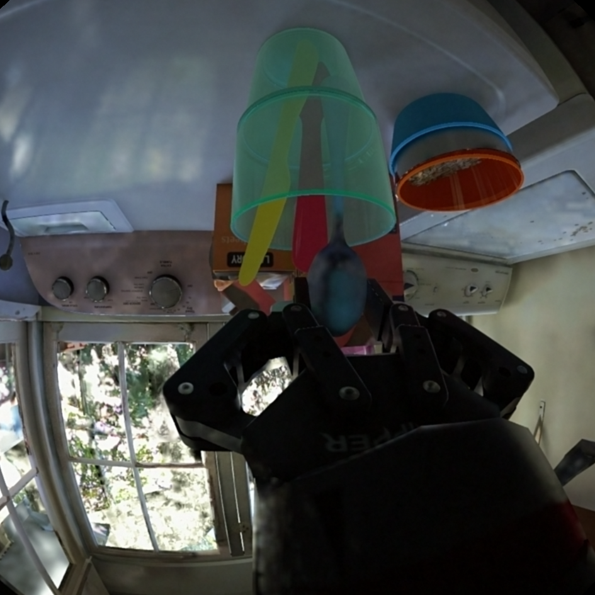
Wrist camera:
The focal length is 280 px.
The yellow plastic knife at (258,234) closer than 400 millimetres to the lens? yes
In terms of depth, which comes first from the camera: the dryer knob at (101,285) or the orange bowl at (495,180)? the orange bowl
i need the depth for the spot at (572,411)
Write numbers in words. five hundred ninety-eight millimetres
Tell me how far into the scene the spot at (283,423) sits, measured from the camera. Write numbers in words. seventy-one millimetres
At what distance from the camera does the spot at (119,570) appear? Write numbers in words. five hundred sixty-four millimetres
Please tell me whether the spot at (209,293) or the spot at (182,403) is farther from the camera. the spot at (209,293)
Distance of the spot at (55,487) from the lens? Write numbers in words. five hundred forty-five millimetres
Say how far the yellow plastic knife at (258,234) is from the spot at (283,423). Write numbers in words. one hundred seventeen millimetres
